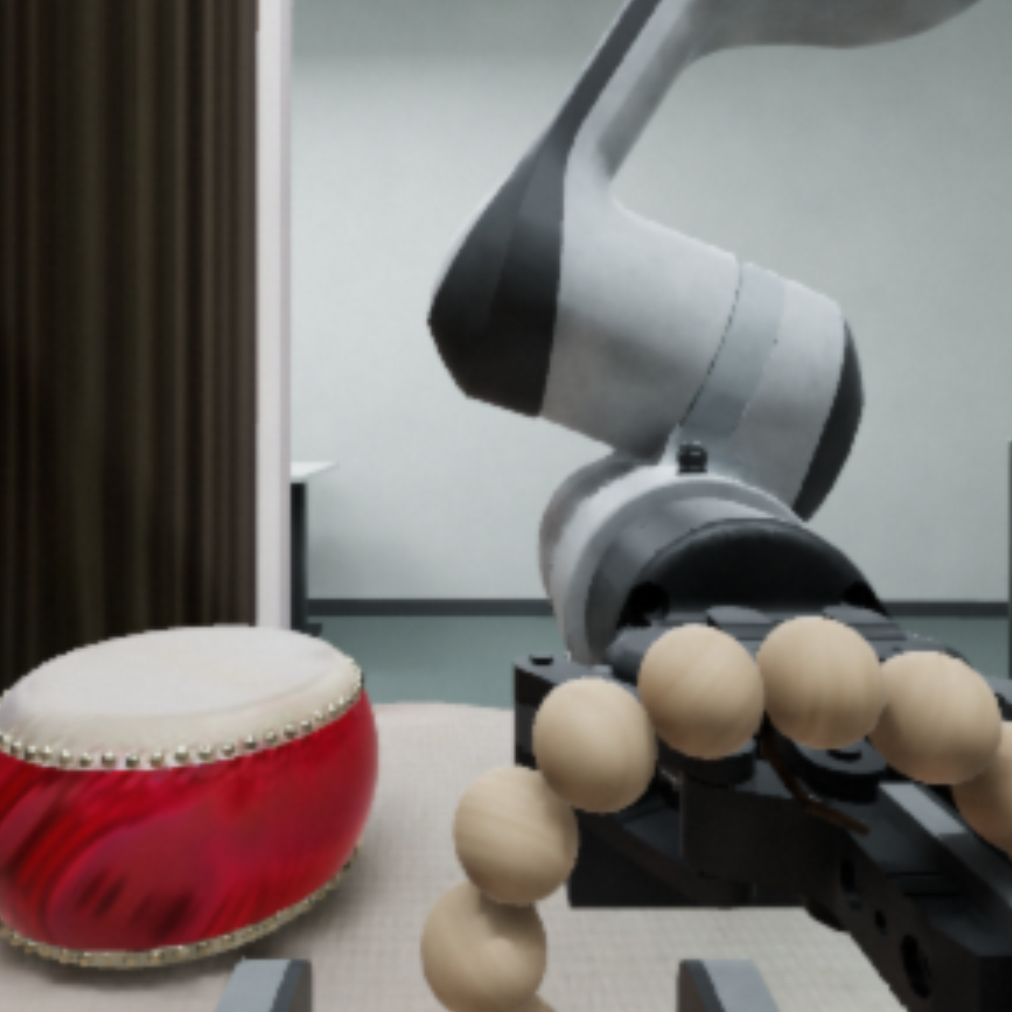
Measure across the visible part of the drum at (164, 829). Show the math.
Physical span ≈ 20.9 cm
Edge pixels: (164, 630), (164, 962)
Apparent span = 962 - 630 = 332 px
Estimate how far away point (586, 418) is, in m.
0.330
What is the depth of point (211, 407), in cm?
98.1
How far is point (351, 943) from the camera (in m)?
0.439
